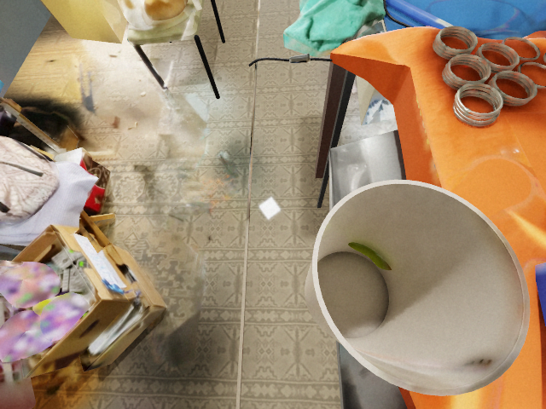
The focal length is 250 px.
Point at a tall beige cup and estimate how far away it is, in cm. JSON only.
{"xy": [427, 274], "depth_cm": 14.6}
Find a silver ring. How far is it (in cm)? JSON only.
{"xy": [482, 84], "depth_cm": 21.2}
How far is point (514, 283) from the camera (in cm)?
9.0
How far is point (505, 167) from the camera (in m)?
0.192
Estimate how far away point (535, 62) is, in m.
0.233
